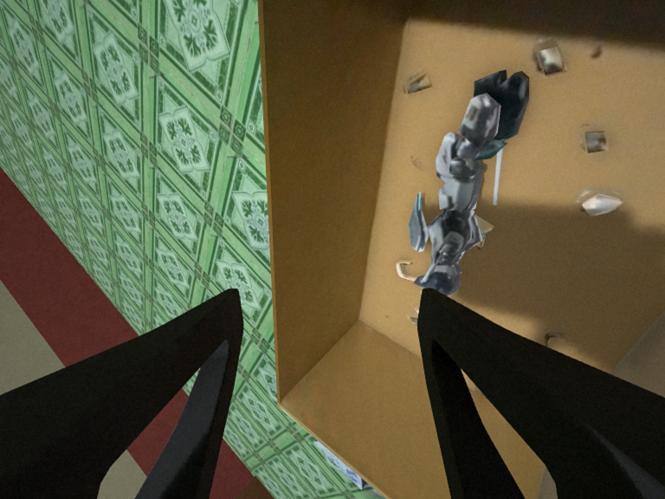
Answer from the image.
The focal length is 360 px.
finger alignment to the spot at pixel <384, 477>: Right by 3.7 cm / down by 20.0 cm
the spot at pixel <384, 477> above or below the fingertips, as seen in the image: Below
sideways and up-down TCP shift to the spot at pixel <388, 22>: Right by 3.1 cm / up by 7.6 cm
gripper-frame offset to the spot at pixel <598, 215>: Right by 14.3 cm / down by 1.4 cm / forward by 9.6 cm
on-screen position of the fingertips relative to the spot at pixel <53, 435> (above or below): Above
